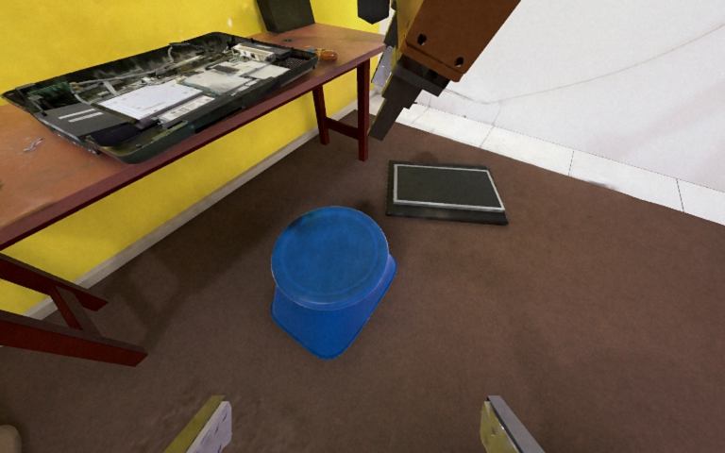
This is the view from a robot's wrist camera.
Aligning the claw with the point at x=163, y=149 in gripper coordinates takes 302 millimetres to the left and 154 millimetres up.
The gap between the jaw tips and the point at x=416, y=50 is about 180 millimetres.
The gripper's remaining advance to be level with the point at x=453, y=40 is 67 millimetres.
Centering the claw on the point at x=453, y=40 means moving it 53 millimetres to the right and 164 millimetres up.
